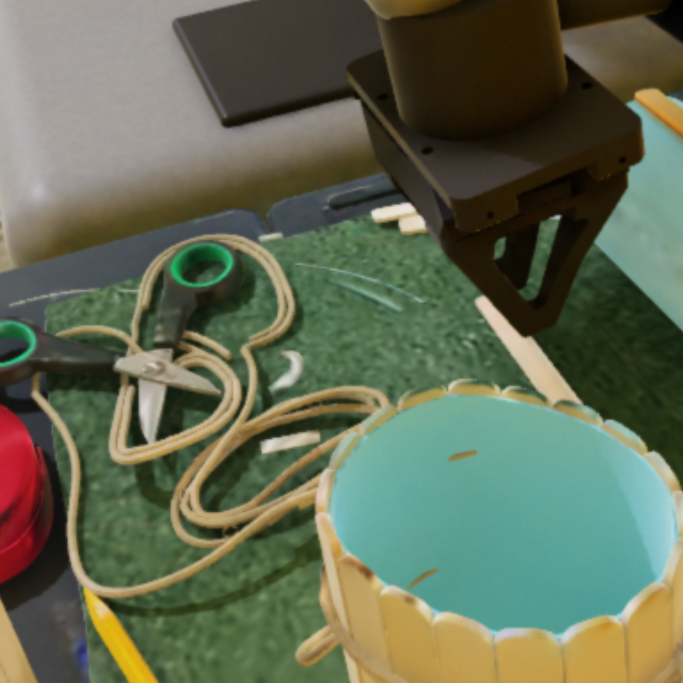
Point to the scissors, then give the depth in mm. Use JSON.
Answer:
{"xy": [54, 354], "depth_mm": 475}

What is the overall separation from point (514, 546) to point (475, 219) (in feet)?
0.341

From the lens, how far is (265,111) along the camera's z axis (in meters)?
0.678

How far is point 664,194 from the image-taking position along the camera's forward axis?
0.439 meters

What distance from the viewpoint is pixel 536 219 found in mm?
389

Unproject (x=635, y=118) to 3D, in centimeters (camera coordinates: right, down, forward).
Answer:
(9.0, -6.9, 36.3)

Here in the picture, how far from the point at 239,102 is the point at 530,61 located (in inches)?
13.72

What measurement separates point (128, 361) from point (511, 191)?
0.185 meters

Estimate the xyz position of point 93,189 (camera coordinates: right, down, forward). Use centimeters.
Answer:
(-13.9, -8.5, 65.1)

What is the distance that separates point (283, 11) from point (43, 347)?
1.225 feet

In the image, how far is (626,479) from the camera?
258mm

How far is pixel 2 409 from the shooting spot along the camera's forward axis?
45.7 cm

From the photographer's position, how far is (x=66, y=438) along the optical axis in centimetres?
45.0

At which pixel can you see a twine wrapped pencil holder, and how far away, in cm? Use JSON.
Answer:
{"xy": [450, 504], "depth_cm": 29.3}

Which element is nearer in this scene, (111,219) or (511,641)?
(511,641)

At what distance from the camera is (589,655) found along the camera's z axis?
220 mm

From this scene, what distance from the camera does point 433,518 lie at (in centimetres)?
29.5

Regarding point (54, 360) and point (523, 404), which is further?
point (54, 360)

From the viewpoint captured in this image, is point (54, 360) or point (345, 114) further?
point (345, 114)
